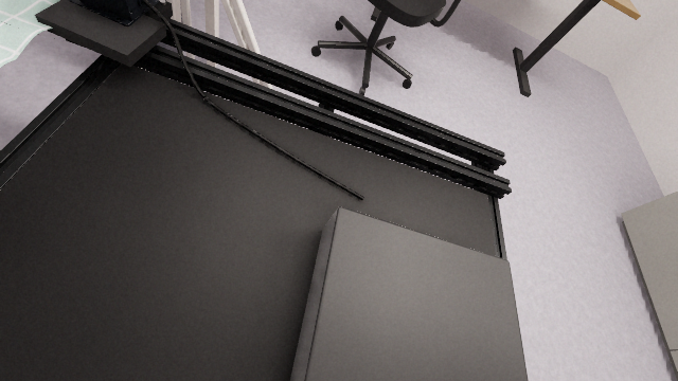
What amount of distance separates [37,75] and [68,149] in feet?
3.936

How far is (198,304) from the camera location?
33.9cm

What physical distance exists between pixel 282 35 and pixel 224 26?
0.318 metres

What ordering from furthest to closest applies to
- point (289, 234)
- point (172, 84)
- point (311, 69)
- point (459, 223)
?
point (311, 69)
point (459, 223)
point (172, 84)
point (289, 234)

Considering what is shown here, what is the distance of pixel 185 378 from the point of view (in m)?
0.304

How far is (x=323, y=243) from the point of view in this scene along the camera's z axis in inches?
15.47

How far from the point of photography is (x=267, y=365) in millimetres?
332

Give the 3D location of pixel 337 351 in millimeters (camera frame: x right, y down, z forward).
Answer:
(-2, 158, 296)

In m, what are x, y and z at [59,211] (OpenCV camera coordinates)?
(-0.313, 0.023, 0.340)

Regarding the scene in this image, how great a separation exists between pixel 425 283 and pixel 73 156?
1.503ft

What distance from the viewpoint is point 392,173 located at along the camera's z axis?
53.4 cm

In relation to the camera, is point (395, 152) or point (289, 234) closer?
point (289, 234)

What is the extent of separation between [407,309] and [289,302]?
0.141 metres

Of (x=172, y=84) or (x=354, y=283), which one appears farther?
(x=172, y=84)

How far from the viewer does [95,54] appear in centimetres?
129.1

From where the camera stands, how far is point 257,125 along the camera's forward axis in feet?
1.604

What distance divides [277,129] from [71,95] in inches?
11.09

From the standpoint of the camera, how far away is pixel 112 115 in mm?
416

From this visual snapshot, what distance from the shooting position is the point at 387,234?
1.255 feet

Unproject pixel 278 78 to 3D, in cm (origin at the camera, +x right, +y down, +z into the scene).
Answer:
(-10.9, -20.1, 54.4)

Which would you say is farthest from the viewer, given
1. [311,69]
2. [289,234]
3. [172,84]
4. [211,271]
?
[311,69]

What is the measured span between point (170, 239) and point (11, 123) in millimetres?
1189

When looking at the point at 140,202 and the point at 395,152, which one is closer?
the point at 140,202
